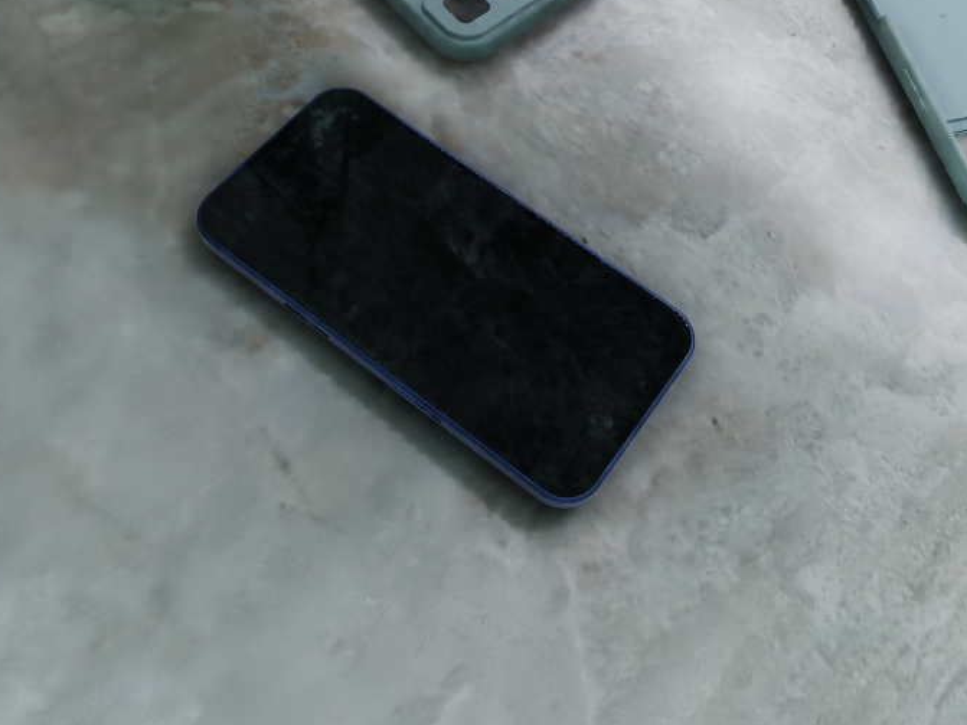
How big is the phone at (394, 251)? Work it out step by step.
Real span ≈ 14.6 cm
Endpoints: (255, 152), (641, 427)
Span in the image = √((641 - 255)² + (427 - 152)²) = 474 px
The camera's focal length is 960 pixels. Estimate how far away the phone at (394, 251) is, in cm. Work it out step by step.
Distance from the camera = focal length · real span / span in the image = 960 · 14.6 / 474 = 29.6 cm
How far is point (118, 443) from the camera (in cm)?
26.6
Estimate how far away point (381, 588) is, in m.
0.257
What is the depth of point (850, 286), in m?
0.314
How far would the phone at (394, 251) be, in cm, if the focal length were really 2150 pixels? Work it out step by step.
Distance from the camera = focal length · real span / span in the image = 2150 · 14.6 / 474 = 66.2 cm
